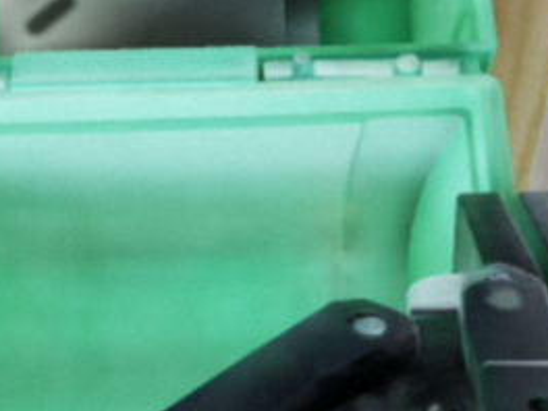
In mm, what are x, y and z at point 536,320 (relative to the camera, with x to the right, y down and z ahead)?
(32, 14, 117)

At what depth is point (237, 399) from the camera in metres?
0.106

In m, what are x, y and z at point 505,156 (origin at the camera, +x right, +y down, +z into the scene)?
(0.042, -0.009, 0.174)

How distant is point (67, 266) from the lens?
0.684ft

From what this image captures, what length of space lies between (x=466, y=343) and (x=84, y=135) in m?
0.100

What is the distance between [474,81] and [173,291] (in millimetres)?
76

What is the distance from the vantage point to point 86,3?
22.8 centimetres

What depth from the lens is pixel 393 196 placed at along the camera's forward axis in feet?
0.672

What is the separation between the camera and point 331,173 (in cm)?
20.0

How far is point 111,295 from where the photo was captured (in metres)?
0.206

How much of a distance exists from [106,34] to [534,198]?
11.2cm

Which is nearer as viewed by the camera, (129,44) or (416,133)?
(416,133)

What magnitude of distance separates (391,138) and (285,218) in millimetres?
29

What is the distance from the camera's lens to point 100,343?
0.663ft

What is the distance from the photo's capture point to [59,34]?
0.745 feet

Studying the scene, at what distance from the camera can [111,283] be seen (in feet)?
0.680

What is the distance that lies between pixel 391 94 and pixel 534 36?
0.315 feet

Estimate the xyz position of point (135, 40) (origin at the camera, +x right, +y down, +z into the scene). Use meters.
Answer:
(-0.032, -0.038, 0.228)

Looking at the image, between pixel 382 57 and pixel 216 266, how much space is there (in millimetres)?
57
